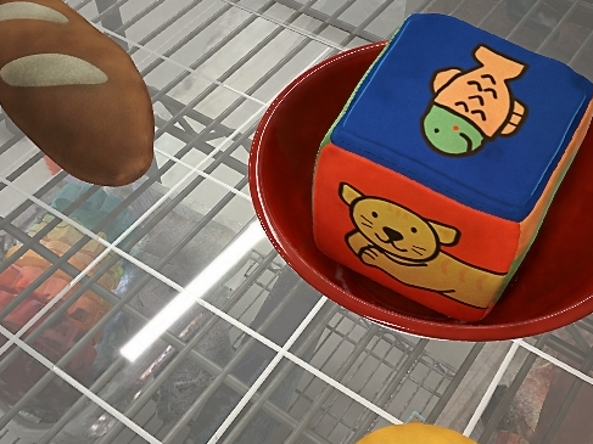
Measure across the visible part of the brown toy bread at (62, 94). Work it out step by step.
Actual span ≈ 6.5 cm
Edges: (23, 134), (116, 41)
Span in the image = √((116 − 23)² + (134 − 41)²) = 132 px
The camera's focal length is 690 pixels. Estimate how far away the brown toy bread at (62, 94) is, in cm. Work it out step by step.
Distance from the camera = focal length × actual span ÷ span in the image = 690 × 6.5 ÷ 132 = 34.0 cm
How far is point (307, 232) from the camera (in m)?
0.30
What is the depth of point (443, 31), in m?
0.26
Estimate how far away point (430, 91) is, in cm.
24.4
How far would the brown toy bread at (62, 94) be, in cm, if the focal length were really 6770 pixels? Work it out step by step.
Distance from the camera = focal length × actual span ÷ span in the image = 6770 × 6.5 ÷ 132 = 333.4 cm
